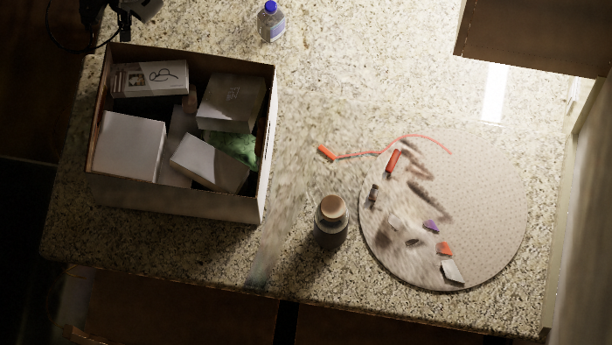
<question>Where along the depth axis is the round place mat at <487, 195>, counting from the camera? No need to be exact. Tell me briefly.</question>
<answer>Approximately 4.6m.</answer>
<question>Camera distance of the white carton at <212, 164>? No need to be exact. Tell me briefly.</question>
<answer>Roughly 4.4m.</answer>
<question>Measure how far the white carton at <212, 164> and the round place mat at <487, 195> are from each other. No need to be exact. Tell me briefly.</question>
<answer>~0.7m</answer>
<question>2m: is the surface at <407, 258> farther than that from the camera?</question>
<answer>yes</answer>
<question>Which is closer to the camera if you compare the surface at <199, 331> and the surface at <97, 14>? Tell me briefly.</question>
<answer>the surface at <97, 14></answer>
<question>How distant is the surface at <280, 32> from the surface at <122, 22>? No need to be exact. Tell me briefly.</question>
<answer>0.6m or so.</answer>
